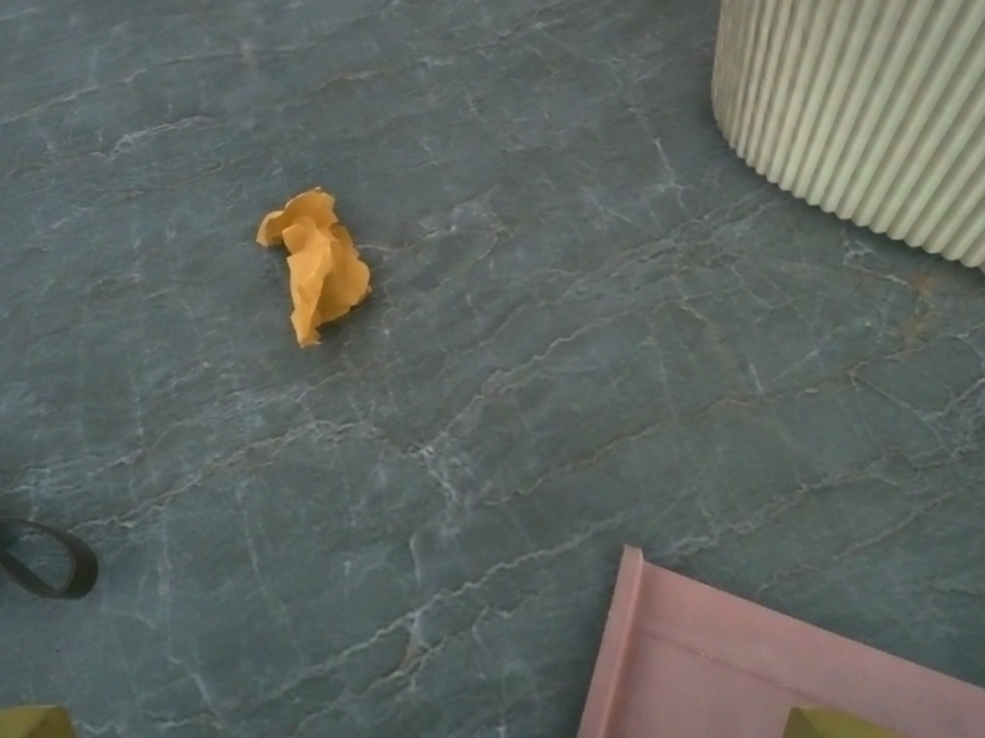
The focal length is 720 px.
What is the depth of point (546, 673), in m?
0.168
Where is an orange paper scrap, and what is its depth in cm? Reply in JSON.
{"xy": [316, 281], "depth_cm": 20.5}
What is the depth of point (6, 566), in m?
0.176
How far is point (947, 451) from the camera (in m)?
0.184
